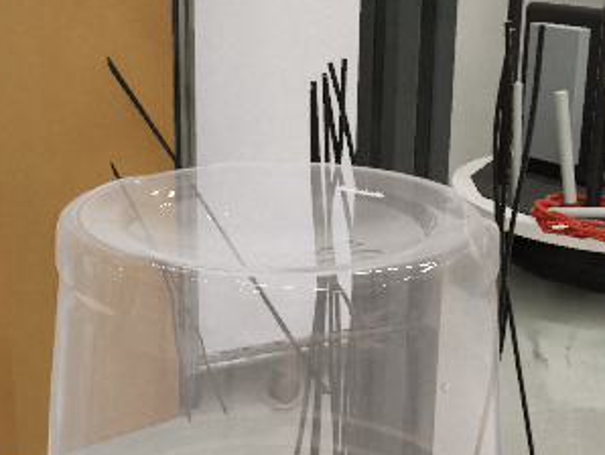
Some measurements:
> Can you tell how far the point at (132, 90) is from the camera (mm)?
Around 1866 mm
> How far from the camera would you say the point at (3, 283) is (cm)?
Around 179.9 cm
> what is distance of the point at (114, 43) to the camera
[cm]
Around 182.1 cm
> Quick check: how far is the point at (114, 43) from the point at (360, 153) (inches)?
Around 27.9 in
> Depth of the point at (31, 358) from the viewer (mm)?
Around 1869 mm
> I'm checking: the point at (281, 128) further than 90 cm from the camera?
Yes
